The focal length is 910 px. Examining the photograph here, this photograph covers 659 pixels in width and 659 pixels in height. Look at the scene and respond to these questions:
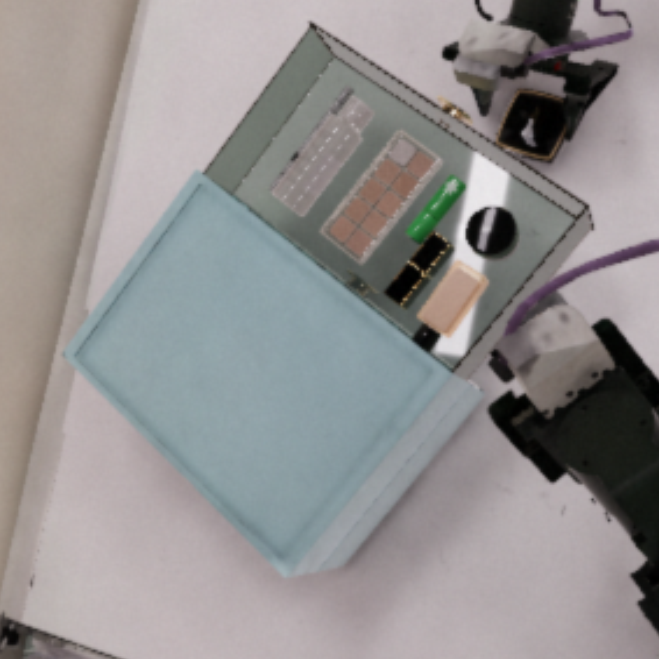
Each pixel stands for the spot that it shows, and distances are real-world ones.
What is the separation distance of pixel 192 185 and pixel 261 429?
0.827 feet

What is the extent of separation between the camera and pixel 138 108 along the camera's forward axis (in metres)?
1.127

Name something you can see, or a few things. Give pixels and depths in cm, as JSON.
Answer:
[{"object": "tan foundation bottle", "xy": [443, 308], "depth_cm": 84.1}, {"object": "clear eyeshadow palette", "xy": [394, 185], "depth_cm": 88.9}, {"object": "clear plastic bottle", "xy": [317, 173], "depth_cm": 89.4}]

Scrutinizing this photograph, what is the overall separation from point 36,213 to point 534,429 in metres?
0.672

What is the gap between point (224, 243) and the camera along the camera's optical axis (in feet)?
2.865

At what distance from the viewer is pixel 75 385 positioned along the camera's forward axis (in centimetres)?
109.2

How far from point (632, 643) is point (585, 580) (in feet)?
0.221

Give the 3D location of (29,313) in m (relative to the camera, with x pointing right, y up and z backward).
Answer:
(-0.357, 0.018, -1.060)

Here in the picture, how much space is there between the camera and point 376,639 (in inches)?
36.25

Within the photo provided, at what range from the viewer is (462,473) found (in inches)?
36.26

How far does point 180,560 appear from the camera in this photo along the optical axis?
1007 millimetres

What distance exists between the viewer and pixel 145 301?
892 mm

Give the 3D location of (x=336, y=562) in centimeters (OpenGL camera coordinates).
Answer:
(0.6, -23.5, -90.7)

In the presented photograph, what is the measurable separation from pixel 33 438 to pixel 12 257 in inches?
9.07

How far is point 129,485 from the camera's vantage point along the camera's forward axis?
1.045m
